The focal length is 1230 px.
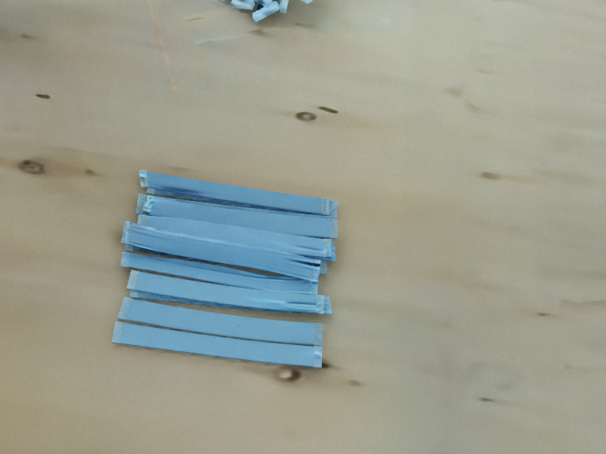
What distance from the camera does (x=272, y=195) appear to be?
57.5 centimetres

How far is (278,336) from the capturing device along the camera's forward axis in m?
0.523

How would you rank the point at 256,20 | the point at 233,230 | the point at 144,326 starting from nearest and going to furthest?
the point at 144,326
the point at 233,230
the point at 256,20

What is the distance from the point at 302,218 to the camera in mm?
561

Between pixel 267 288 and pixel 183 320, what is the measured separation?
4.1 centimetres

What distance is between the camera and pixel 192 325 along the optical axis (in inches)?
20.49

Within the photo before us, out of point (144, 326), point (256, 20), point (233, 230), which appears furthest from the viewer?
point (256, 20)

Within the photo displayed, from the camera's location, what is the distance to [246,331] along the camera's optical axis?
522 mm

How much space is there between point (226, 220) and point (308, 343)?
72 millimetres

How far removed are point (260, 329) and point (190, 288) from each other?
36 millimetres

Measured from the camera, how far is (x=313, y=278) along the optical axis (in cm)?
54.3

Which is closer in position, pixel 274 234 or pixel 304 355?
pixel 304 355

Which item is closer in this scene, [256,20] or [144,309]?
[144,309]

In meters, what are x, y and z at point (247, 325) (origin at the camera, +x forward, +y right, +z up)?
(0.524, -0.024, -0.042)

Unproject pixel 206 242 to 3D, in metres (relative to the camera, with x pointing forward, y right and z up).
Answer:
(0.543, -0.043, -0.007)

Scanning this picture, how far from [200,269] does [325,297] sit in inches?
2.21

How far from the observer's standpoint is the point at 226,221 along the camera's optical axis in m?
0.555

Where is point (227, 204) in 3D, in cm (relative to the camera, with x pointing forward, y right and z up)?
(57.1, -3.5, 1.0)

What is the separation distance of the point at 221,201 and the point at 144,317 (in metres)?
0.077

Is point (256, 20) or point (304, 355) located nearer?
point (304, 355)

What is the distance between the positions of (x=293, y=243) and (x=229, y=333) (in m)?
0.056

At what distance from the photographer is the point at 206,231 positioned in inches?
21.55

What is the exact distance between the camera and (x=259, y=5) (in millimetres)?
666
